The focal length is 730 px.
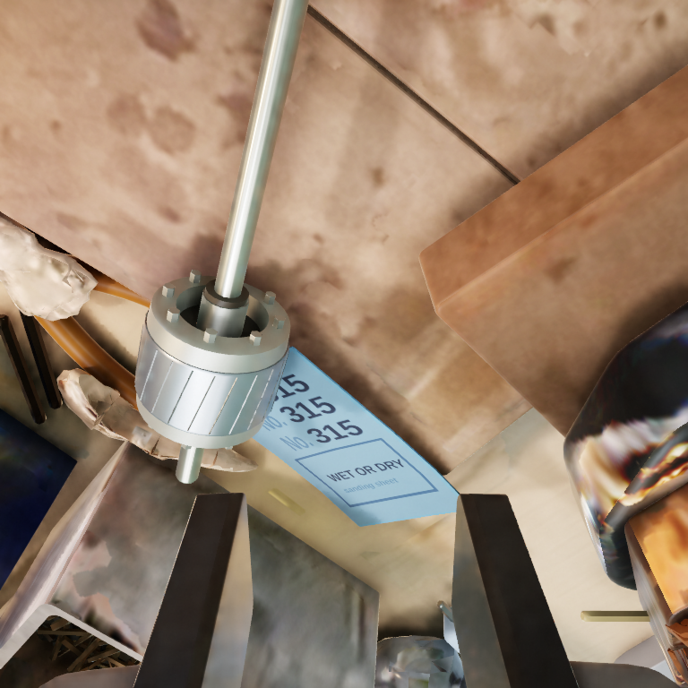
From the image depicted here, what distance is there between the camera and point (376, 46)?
196 millimetres

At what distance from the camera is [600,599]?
1.116 feet

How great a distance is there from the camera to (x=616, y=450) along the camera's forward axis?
7.14 inches

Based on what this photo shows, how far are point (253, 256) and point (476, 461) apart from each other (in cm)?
13.4

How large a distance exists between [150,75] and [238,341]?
0.260 feet

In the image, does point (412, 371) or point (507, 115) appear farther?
point (412, 371)

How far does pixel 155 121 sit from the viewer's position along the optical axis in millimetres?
213

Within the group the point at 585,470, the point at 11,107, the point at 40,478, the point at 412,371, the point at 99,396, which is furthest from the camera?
the point at 40,478

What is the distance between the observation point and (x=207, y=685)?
2.98 inches

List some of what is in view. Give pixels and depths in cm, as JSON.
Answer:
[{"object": "blue sandpaper sheet", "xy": [357, 468], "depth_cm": 28.8}, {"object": "silver metal rotor", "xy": [235, 378], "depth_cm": 20.7}]

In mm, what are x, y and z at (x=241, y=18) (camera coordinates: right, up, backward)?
(-28, 87, -196)

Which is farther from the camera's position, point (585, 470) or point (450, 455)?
point (450, 455)

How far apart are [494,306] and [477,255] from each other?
0.014 meters

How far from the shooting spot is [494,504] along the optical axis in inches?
3.91

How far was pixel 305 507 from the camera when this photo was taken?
32.6 centimetres

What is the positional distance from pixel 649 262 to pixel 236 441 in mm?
128

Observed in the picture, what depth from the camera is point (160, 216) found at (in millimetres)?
229

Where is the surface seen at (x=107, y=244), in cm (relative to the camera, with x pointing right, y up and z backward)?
(-7.7, 3.2, -23.6)
